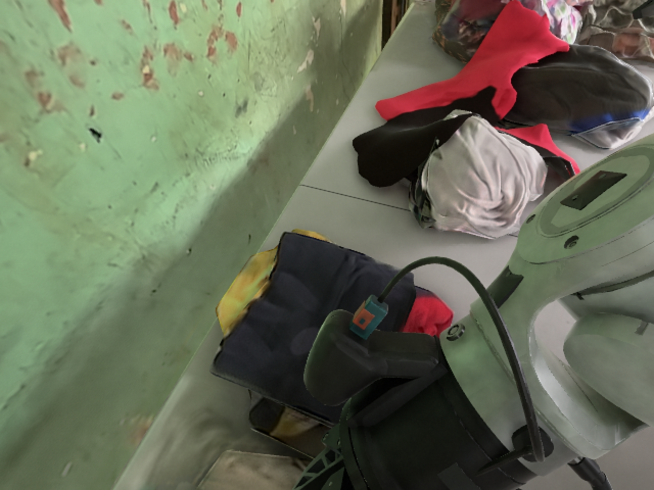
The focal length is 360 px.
measured depth of the crumpled white garment at [465, 198]:
38.6 centimeters
distance between the crumpled white garment at [465, 198] and pixel [522, 215]:
10.4 centimeters
deeper object, pixel [408, 240] vs pixel [457, 8]:
pixel [457, 8]
farther of pixel [414, 406] and pixel [558, 49]:
pixel [558, 49]
distance camera to pixel [286, 330]:
31.7 centimeters
camera-to-pixel [368, 395] distance:
18.2 centimeters
